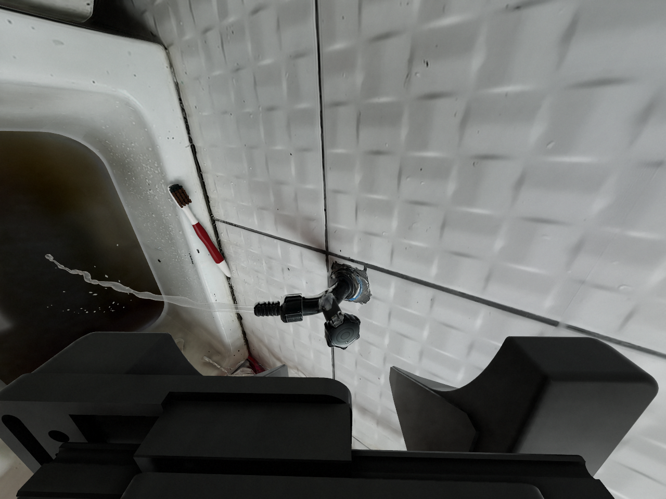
Input: In three-dimensional space, how far apart are the black tap fixture located at x=338, y=338 and the black wall tap located at x=343, y=287?
Output: Roughly 6.0 centimetres.
Input: Could you check if the black wall tap located at x=343, y=287 is closer to the camera than 10 centimetres?
Output: Nope.
Input: Is the black tap fixture located at x=338, y=338 nearer the camera than the surface at x=466, y=379, or is it the reverse?
Output: The black tap fixture located at x=338, y=338.
Input: Is the surface at x=521, y=155 more in the foreground than the surface at x=122, y=24?
Output: Yep.
